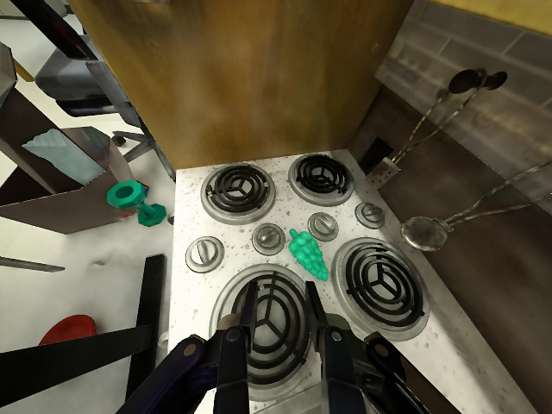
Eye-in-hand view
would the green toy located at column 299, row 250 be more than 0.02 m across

Yes.

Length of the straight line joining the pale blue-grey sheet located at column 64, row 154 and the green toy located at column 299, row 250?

0.85 m.

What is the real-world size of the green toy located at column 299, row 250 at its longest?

0.08 m.

